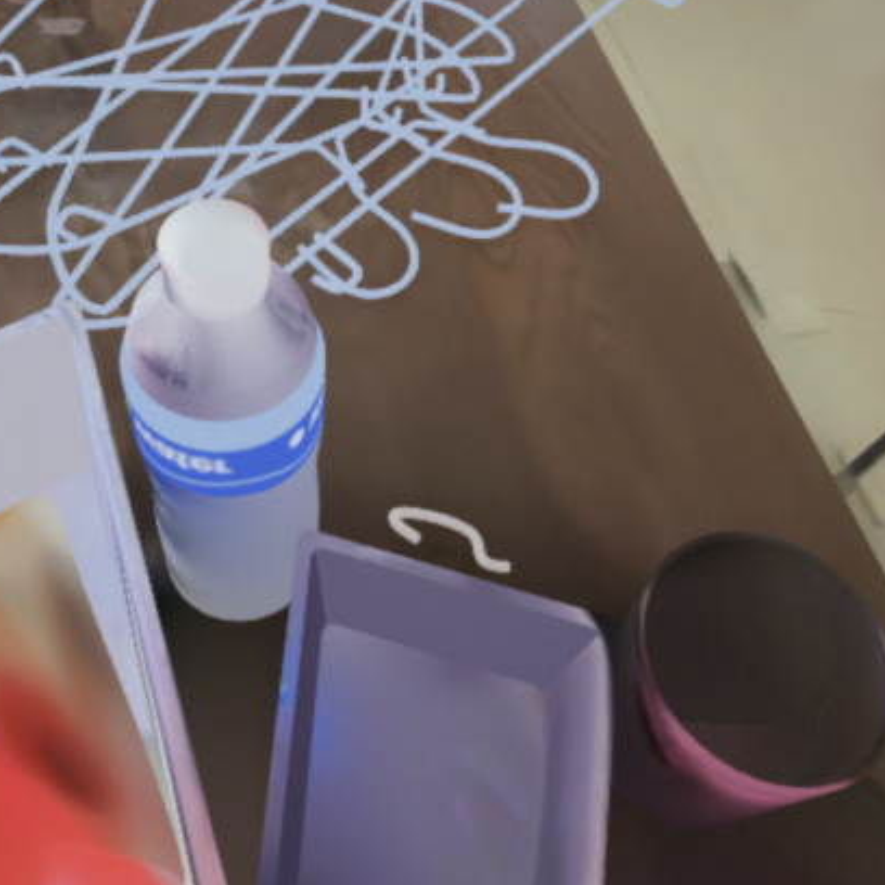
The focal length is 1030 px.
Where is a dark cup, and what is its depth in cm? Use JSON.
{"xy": [755, 649], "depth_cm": 42.3}
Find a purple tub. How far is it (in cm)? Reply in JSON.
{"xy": [389, 682], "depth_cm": 43.1}
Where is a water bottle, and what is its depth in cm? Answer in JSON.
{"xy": [217, 398], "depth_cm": 31.0}
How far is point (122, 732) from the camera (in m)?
0.330
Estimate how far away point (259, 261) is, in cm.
29.1
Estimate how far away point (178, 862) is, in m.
0.309
